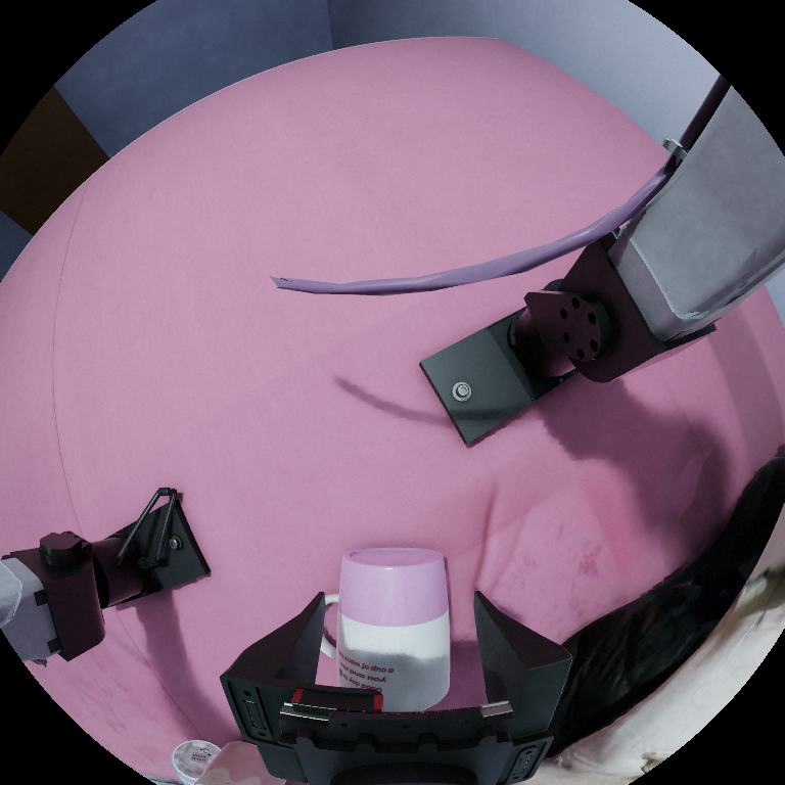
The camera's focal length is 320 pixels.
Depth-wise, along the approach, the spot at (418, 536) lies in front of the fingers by 7 centimeters.
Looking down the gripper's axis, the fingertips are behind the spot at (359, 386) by 8 centimeters.
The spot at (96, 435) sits 37 centimeters from the gripper's fingertips.
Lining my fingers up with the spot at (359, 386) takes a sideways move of 3 centimeters left.
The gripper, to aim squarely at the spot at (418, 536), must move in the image up.
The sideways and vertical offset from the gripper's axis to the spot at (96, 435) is 35 centimeters left and 9 centimeters up.
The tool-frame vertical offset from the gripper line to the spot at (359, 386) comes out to 15 centimeters up.
